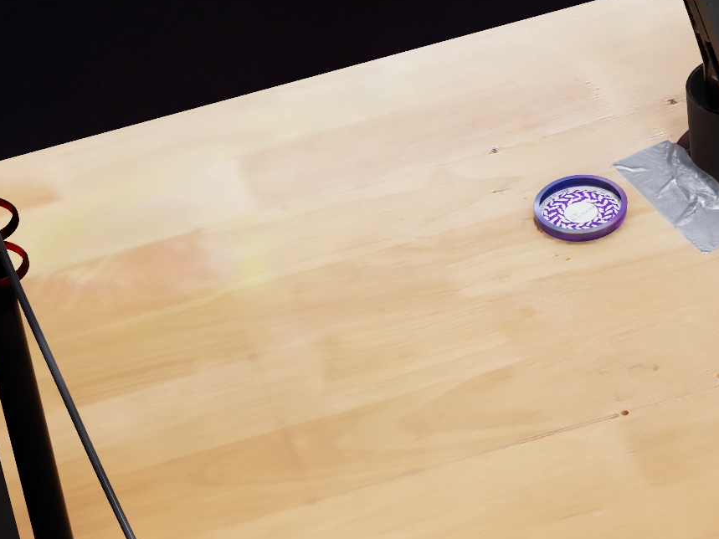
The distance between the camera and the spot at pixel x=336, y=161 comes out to 7.3 feet.
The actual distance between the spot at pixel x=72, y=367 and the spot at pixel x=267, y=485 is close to 0.6 feet.
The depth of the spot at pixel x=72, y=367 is 6.8 feet.
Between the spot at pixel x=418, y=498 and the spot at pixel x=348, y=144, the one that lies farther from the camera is the spot at pixel x=348, y=144.
